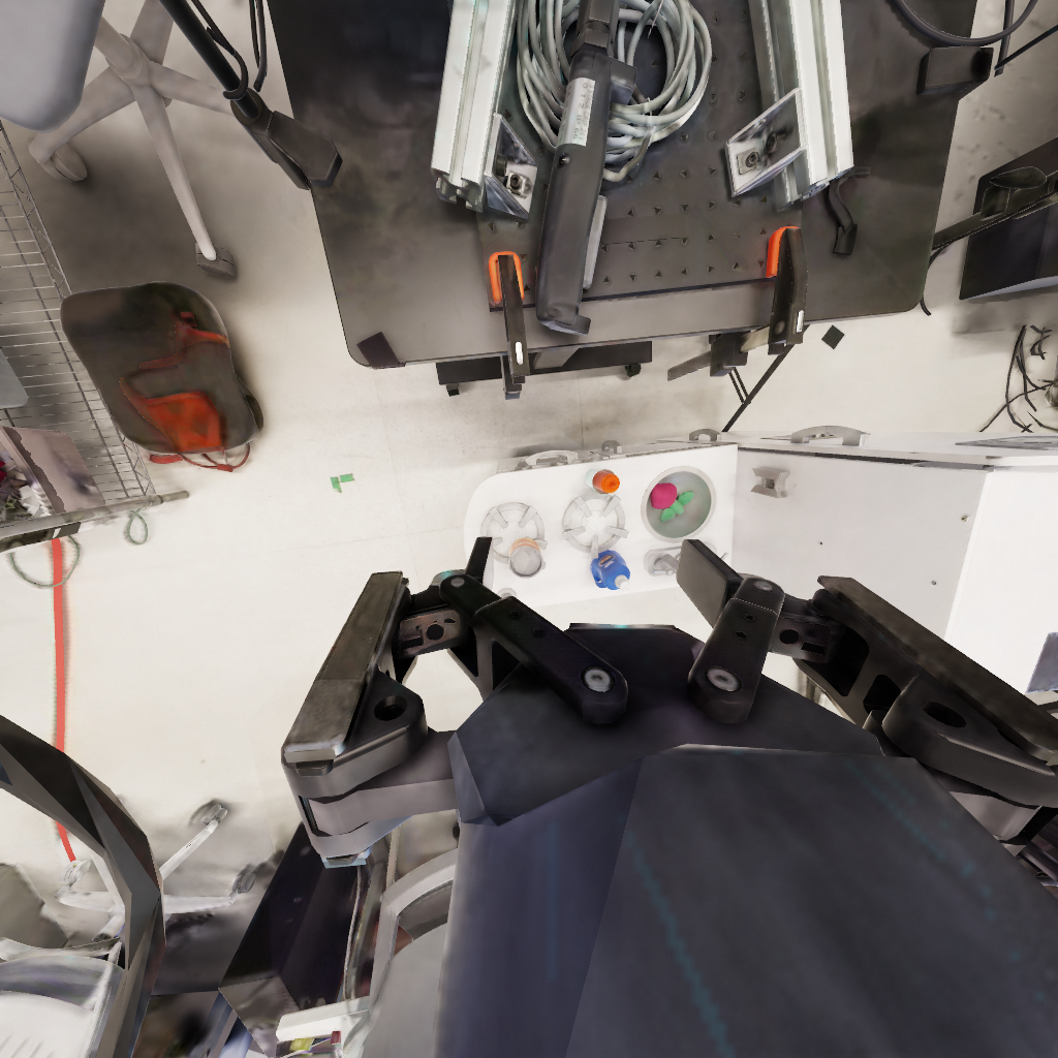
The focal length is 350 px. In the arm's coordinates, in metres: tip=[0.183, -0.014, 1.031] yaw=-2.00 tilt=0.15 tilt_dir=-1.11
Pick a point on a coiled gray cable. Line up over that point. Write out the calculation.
Coiled gray cable: pixel (679, 35)
Going straight down, the gripper lands at: (508, 447)
Error right in the image ~ 0.108 m
Error up in the image ~ 0.354 m
Image right, in the arm's axes = (cos(yaw), sin(yaw)) = (cos(-2.00), sin(-2.00)) = (-0.416, -0.909)
Image up, in the arm's axes = (-sin(yaw), cos(yaw)) = (0.909, -0.416)
Move = error right * image right + error up * image up = 0.108 * (-0.416, -0.909) + 0.354 * (0.909, -0.416) = (0.277, -0.245) m
New position = tip + move = (0.183, -0.014) + (0.277, -0.245) = (0.460, -0.259) m
Length of the move = sqrt(0.277**2 + (-0.245)**2) = 0.370 m
Lined up before the move (within 0.02 m)? 0.370 >= 0.02, so no
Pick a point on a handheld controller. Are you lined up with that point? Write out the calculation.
Handheld controller: pixel (565, 249)
Going straight down, the gripper lands at: (508, 447)
Error right in the image ~ 0.020 m
Error up in the image ~ 0.199 m
Image right, in the arm's axes = (cos(yaw), sin(yaw)) = (cos(-2.00), sin(-2.00)) = (-0.416, -0.909)
Image up, in the arm's axes = (-sin(yaw), cos(yaw)) = (0.909, -0.416)
Move = error right * image right + error up * image up = 0.020 * (-0.416, -0.909) + 0.199 * (0.909, -0.416) = (0.173, -0.101) m
New position = tip + move = (0.183, -0.014) + (0.173, -0.101) = (0.356, -0.115) m
Length of the move = sqrt(0.173**2 + (-0.101)**2) = 0.200 m
Lined up (within 0.02 m)? 0.200 >= 0.02, so no
